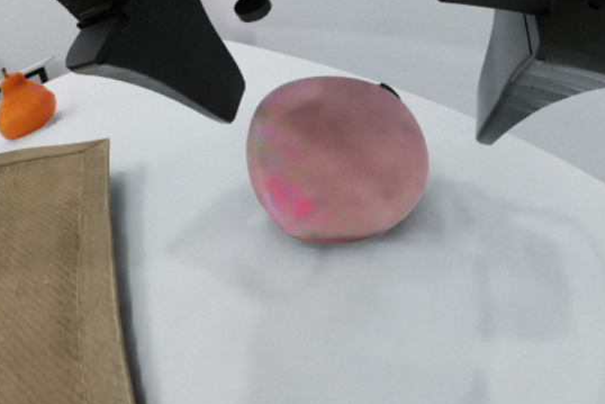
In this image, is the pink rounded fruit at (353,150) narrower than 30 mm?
no
